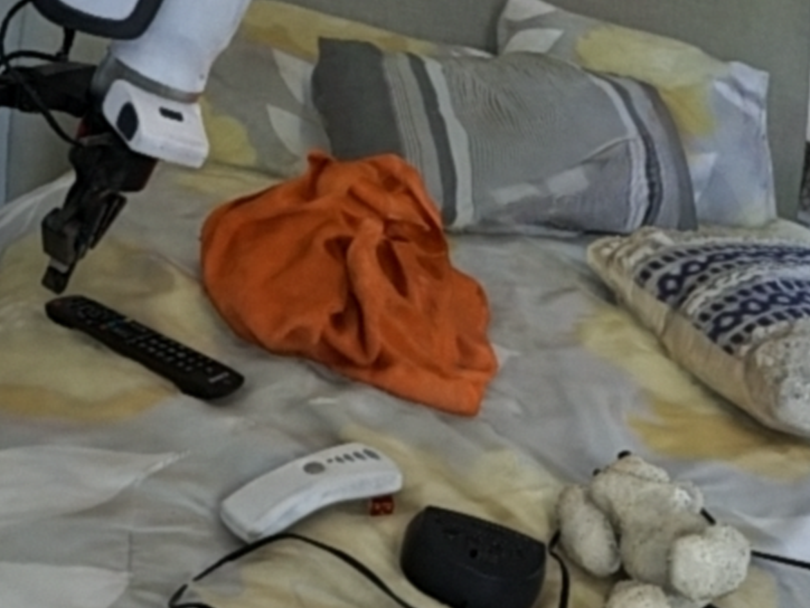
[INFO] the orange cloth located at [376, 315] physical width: 32.4 cm
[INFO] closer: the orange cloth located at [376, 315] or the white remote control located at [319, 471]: The white remote control
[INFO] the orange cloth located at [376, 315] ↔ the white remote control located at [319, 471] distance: 18.4 cm
